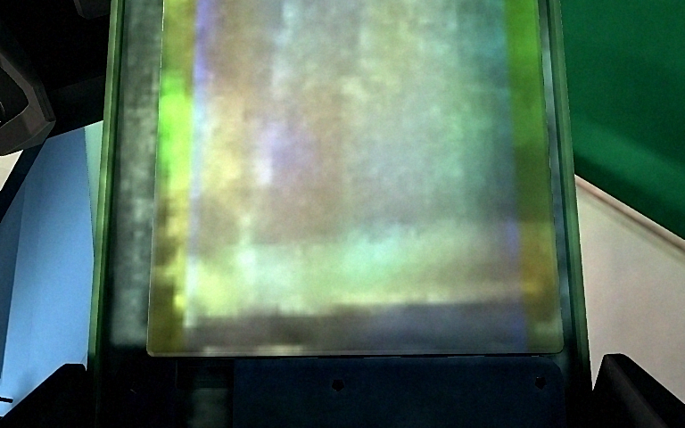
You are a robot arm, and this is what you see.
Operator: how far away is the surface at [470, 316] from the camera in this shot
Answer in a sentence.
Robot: The surface at [470, 316] lies at roughly 12.0 cm from the camera.
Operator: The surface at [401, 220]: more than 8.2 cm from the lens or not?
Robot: yes
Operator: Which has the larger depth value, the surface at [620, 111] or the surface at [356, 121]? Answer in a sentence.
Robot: Out of the surface at [620, 111] and the surface at [356, 121], the one further from the camera is the surface at [620, 111].
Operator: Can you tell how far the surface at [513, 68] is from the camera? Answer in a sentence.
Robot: Looking through the camera, the surface at [513, 68] is about 12.9 cm away.
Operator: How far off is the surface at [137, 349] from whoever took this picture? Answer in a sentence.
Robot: The surface at [137, 349] is at a depth of 12.2 cm.
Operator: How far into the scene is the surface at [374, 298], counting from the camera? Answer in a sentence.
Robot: Along the camera's viewing axis, the surface at [374, 298] is 12.1 cm out.
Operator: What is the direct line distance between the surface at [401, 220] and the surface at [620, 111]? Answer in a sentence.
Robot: Measured point to point, the surface at [401, 220] and the surface at [620, 111] are 20.4 cm apart.
